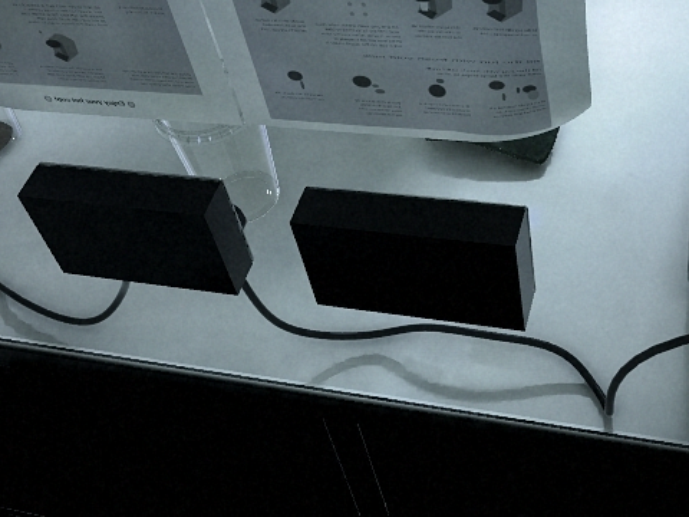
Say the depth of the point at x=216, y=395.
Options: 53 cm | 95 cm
95 cm
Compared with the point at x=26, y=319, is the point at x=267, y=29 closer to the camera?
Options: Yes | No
Yes
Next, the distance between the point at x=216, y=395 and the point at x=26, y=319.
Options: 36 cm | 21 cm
21 cm
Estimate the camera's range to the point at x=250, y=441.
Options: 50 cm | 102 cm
102 cm
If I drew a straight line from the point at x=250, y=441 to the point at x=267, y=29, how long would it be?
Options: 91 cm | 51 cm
51 cm
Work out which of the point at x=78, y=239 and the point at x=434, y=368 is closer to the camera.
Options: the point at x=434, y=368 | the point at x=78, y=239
the point at x=78, y=239
